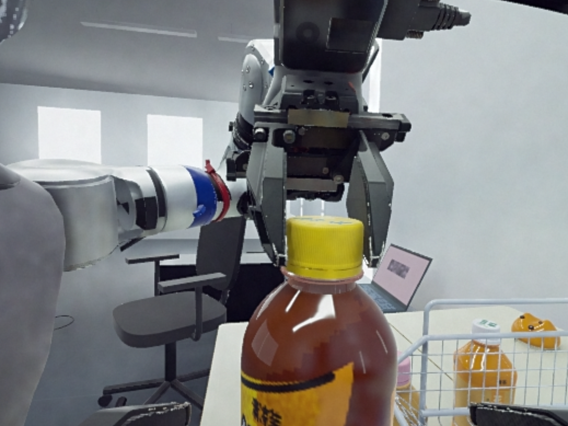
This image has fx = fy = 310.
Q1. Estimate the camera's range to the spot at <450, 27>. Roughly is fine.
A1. approximately 14 cm

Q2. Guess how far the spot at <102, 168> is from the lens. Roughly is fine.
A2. approximately 26 cm

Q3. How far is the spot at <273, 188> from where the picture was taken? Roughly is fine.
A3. approximately 11 cm

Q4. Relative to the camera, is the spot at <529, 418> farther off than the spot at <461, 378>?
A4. no

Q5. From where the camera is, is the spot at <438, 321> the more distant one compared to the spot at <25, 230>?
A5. yes

